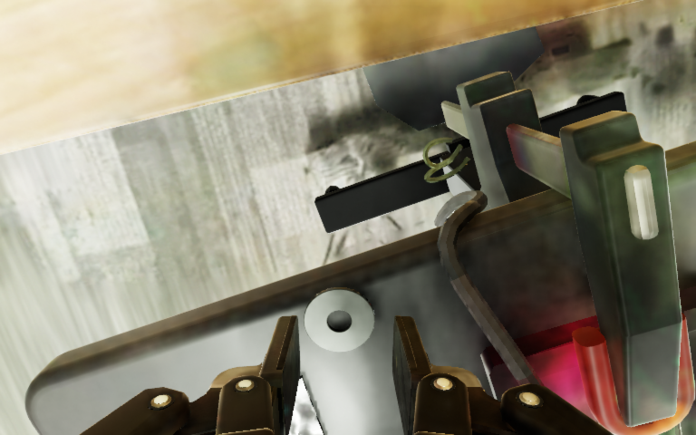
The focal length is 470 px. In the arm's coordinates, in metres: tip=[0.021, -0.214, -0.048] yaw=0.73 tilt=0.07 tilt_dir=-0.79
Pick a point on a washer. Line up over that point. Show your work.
Washer: pixel (334, 340)
Where the gripper would land: (345, 331)
Offset right in the image ≈ -0.004 m
Offset up in the image ≈ -0.003 m
Image right, in the arm's axes = (cos(yaw), sin(yaw)) = (cos(0.73), sin(0.73)) = (0.745, 0.667)
Image up, in the arm's axes = (-sin(yaw), cos(yaw)) = (-0.667, 0.745)
Move = offset right × image right + offset up × image up = -0.004 × (0.745, 0.667) + (-0.003) × (-0.667, 0.745) = (-0.001, -0.005) m
Goal = tip + move = (0.021, -0.214) + (-0.001, -0.005) = (0.020, -0.219) m
Distance to move = √((-0.001)² + (-0.005)²) = 0.005 m
Already lined up (within 0.02 m)? 0.005 < 0.02, so yes
